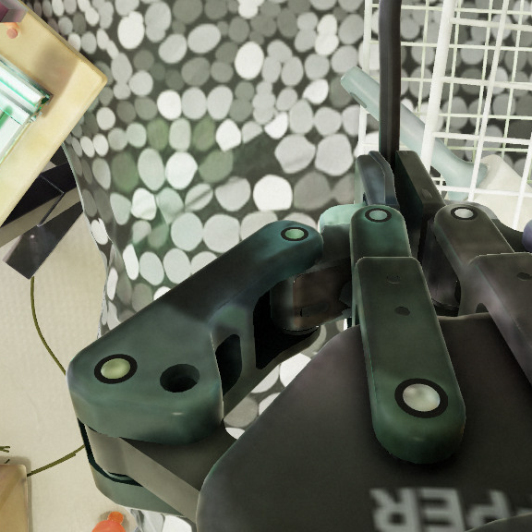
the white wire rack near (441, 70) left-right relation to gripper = right
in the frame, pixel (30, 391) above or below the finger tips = below
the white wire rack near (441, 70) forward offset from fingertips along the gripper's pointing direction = 0.136 m
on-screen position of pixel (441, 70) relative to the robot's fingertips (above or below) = above
